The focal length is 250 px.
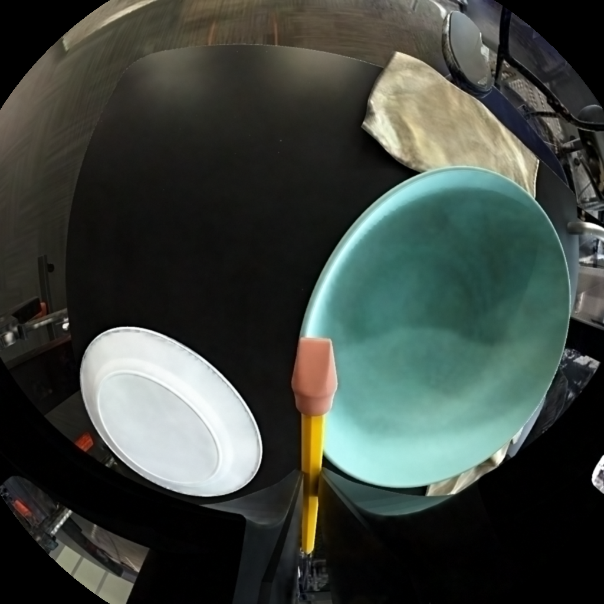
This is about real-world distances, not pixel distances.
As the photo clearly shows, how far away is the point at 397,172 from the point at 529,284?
11.9 centimetres

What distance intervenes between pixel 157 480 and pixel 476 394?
314 mm

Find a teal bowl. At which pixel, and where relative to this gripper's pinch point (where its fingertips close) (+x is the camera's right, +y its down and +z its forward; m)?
(446, 361), offset (0.106, -0.029, 0.073)

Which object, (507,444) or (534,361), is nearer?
(534,361)

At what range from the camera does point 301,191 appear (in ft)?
0.47

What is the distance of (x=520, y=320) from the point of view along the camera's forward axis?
129 mm

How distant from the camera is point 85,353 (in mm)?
157

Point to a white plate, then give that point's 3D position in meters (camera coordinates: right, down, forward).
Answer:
[158, 429], at (-0.118, 0.105, 0.161)

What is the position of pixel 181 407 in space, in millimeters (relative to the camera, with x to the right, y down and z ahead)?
(-89, 78, 156)

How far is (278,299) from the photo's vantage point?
15.5 centimetres

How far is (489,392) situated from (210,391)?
20.6 centimetres

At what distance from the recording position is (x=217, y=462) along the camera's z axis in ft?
0.54

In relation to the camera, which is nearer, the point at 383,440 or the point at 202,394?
the point at 383,440

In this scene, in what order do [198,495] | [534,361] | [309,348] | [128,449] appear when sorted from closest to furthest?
[309,348], [534,361], [128,449], [198,495]

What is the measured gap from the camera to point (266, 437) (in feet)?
0.57

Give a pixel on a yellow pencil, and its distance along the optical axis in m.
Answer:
[309, 370], 0.066 m

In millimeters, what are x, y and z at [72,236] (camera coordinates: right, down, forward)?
(-198, -56, 142)

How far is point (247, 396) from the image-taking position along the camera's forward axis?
16.7 cm

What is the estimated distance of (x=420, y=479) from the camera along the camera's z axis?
10.9 centimetres

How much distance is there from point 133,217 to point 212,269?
0.08 m
